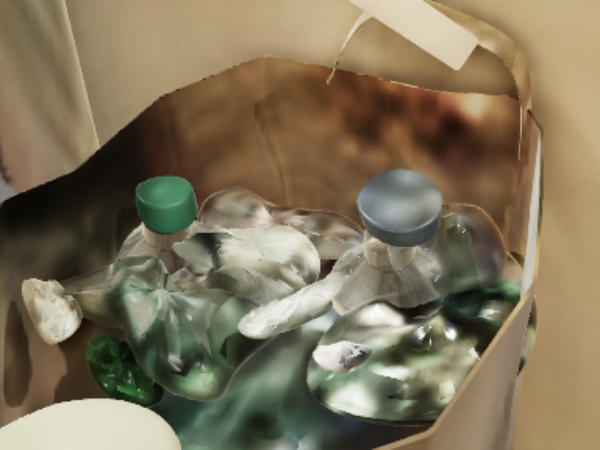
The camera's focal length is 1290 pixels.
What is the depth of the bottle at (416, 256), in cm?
66.9
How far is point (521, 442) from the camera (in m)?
0.87
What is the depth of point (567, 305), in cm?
77.6
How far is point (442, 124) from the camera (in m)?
0.70
